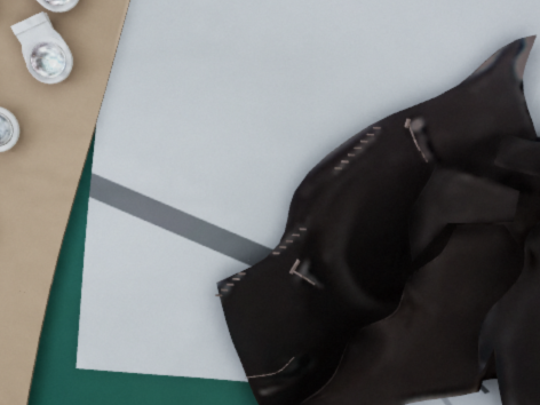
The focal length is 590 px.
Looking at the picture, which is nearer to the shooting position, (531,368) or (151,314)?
(531,368)

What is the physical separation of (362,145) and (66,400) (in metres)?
0.20

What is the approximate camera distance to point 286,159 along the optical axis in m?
0.29

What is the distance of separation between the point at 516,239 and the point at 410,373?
8.4 cm

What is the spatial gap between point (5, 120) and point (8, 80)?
1.9 cm

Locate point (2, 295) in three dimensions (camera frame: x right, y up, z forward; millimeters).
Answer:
(-131, -46, 290)

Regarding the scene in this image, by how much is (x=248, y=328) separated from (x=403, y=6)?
169mm

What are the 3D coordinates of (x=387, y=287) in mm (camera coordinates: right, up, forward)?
(57, -41, 282)

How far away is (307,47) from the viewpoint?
0.923 ft

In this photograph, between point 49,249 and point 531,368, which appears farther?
point 49,249

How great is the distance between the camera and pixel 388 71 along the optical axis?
28.3 centimetres

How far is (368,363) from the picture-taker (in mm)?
283

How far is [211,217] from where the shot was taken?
290 mm

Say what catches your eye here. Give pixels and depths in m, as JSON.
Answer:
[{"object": "dark brown cloth", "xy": [325, 323], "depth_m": 0.281}, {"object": "small white teardrop-shaped holder", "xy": [32, 33], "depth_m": 0.272}]

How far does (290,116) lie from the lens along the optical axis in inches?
11.22

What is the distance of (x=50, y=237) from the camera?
28.8cm

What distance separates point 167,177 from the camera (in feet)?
0.94
